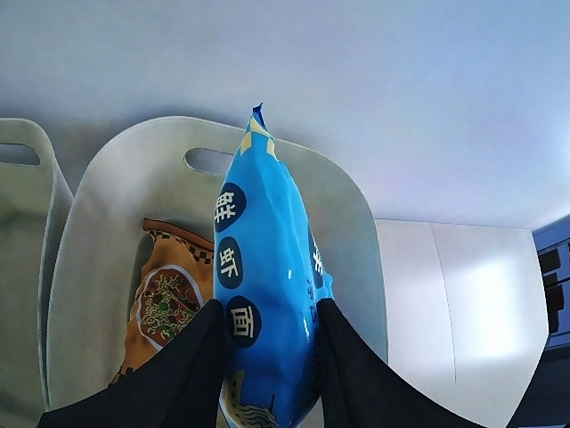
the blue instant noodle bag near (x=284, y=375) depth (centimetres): 5
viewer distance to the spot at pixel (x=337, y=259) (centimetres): 19
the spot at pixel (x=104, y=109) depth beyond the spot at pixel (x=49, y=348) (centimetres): 6
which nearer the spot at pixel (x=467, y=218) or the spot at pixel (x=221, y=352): spot at pixel (x=221, y=352)
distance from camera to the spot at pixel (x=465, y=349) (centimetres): 37
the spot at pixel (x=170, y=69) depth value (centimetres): 11
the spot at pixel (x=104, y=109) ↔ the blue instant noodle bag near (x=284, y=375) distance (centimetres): 17
